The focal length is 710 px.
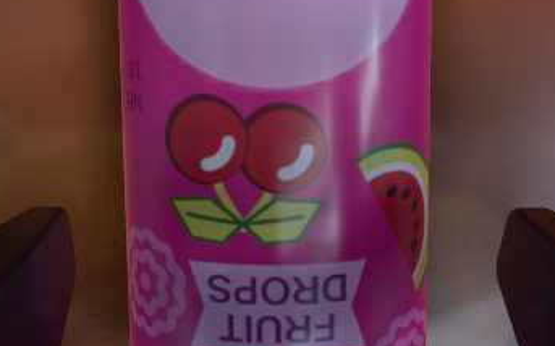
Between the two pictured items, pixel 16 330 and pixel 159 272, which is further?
pixel 159 272

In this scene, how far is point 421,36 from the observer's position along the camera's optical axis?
0.087 metres

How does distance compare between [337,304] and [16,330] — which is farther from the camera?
[337,304]

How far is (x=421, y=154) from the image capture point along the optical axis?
91 mm

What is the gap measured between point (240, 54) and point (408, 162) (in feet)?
0.083

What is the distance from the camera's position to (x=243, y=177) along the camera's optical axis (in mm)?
83

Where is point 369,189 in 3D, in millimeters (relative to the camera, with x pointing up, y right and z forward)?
(-2, 11, 85)

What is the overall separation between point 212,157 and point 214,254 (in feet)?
0.039

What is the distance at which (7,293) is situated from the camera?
63 mm

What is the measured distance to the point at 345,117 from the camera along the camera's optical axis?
0.083m

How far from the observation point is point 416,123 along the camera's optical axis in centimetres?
8.9

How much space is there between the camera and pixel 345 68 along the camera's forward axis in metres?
0.081

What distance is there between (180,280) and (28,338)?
0.023 meters

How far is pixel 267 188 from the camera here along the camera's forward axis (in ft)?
0.272

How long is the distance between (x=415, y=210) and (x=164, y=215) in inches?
1.24

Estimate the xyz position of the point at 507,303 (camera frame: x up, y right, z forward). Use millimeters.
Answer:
(-15, 27, 85)
